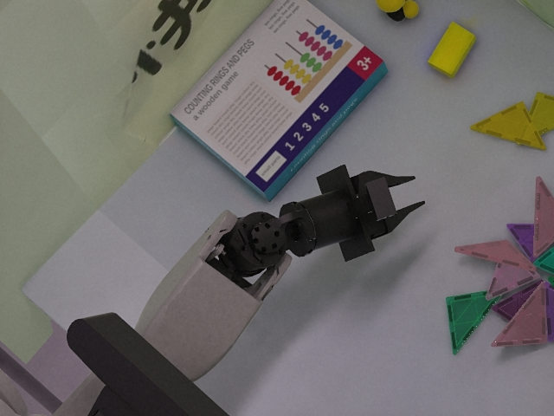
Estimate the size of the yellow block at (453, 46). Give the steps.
True size ≈ 6.1 cm
Endpoints: (439, 70), (464, 29)
Apparent size = √((464 - 439)² + (70 - 29)²) = 48 px
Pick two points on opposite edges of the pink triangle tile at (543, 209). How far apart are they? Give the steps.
True size ≈ 8.4 cm
Endpoints: (543, 182), (543, 250)
Apparent size = 250 - 182 = 68 px
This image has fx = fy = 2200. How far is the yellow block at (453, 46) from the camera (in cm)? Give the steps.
Depth = focal length · true size / apparent size = 2200 · 6.1 / 48 = 279.6 cm
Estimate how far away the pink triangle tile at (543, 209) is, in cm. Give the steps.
Depth = focal length · true size / apparent size = 2200 · 8.4 / 68 = 271.8 cm
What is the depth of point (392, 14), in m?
2.739
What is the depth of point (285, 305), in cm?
265.1
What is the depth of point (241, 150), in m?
2.699
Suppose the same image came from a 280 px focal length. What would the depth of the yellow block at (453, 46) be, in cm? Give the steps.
Depth = focal length · true size / apparent size = 280 · 6.1 / 48 = 35.6 cm
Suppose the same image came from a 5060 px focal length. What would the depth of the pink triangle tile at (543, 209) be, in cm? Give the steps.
Depth = focal length · true size / apparent size = 5060 · 8.4 / 68 = 625.1 cm
